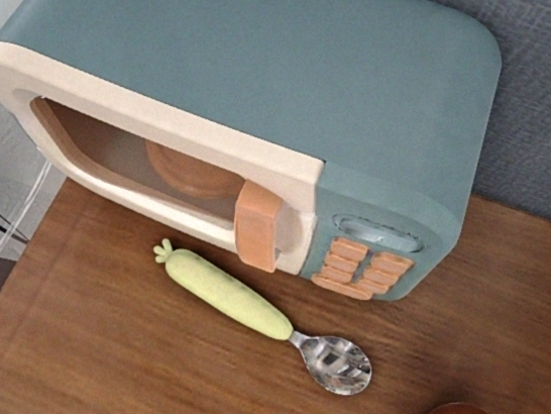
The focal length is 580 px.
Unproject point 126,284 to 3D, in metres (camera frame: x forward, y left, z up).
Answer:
(0.370, 0.094, -0.049)

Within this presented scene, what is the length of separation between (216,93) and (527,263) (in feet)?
0.814

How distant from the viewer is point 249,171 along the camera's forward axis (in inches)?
9.61

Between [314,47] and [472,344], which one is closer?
[314,47]

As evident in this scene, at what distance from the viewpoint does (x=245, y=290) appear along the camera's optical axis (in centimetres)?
35.5

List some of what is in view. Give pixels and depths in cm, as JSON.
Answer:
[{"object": "teal toy microwave", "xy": [149, 117], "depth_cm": 24.1}, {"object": "spoon", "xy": [329, 364], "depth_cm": 35.2}]

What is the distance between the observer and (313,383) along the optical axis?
1.146 feet

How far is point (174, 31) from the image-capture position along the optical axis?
257mm

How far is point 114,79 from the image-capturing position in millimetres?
247

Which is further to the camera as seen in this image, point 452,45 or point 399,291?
point 399,291

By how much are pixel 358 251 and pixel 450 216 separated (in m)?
0.054

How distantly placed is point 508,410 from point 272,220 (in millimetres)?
203

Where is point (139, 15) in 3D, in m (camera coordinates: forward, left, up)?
(0.259, 0.060, 0.085)

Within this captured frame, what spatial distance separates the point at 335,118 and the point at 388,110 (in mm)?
23

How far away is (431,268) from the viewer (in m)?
0.276

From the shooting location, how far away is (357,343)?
358mm

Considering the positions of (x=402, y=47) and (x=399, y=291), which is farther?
(x=399, y=291)

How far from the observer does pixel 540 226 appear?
1.272ft
